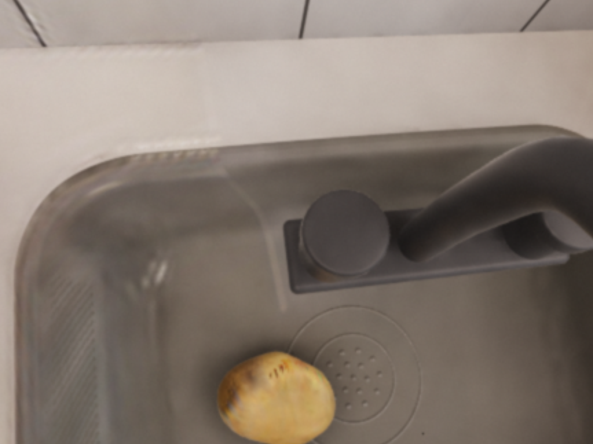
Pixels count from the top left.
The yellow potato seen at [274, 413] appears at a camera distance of 20.9 cm.
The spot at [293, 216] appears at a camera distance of 25.4 cm.
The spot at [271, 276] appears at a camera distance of 25.1 cm.
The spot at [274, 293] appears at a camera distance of 24.9 cm.
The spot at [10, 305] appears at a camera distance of 18.7 cm.
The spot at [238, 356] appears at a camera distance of 24.0 cm.
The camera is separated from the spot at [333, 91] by 21.9 cm.
